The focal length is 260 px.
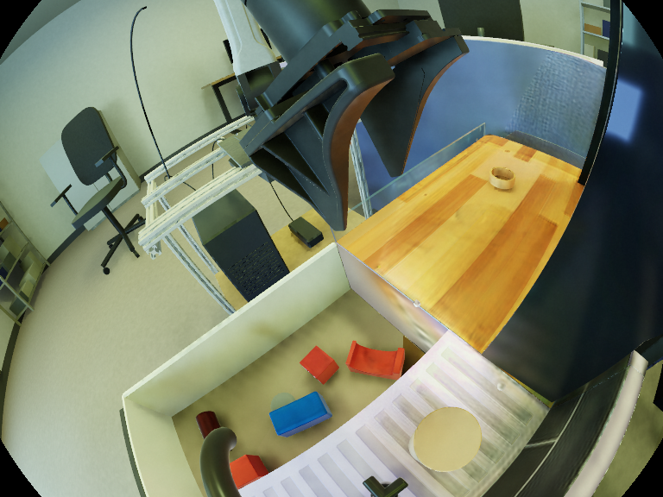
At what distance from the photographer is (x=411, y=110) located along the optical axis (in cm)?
15.8

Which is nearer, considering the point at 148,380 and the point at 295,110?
the point at 295,110

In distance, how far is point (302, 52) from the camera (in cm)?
9.4

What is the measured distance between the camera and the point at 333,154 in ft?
0.36

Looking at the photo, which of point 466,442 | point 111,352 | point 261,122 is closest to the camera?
point 466,442

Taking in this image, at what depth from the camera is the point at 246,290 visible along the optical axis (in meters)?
0.72

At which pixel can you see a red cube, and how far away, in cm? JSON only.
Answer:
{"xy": [323, 369], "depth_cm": 26.7}

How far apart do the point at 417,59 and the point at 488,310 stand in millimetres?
207

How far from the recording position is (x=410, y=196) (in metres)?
0.34

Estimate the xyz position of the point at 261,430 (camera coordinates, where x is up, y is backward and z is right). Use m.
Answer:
(-0.217, -0.253, -0.083)

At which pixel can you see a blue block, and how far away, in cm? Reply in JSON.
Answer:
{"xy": [287, 416], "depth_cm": 23.7}

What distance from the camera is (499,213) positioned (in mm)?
276

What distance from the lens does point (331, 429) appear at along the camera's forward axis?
24.2cm

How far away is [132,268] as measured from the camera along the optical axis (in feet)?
4.64

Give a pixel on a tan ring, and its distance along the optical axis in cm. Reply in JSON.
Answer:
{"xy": [507, 185], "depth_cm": 29.6}

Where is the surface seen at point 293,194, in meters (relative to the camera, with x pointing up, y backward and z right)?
(0.307, -1.466, -0.219)

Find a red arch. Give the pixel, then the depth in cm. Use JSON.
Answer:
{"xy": [365, 364], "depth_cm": 27.7}

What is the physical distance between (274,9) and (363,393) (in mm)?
337

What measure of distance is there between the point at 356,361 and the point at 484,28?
5.086 ft

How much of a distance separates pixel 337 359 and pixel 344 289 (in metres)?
0.10

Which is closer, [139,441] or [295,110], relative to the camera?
[295,110]
